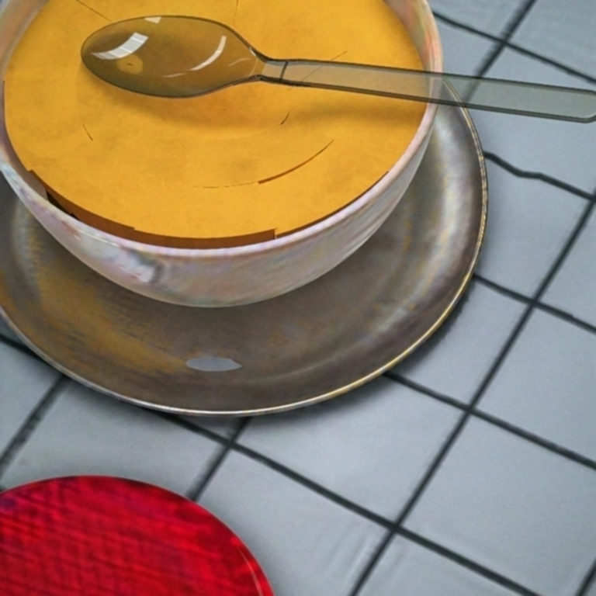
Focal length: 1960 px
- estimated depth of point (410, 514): 0.48 meters
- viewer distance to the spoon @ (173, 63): 0.50 meters
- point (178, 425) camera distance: 0.50 meters
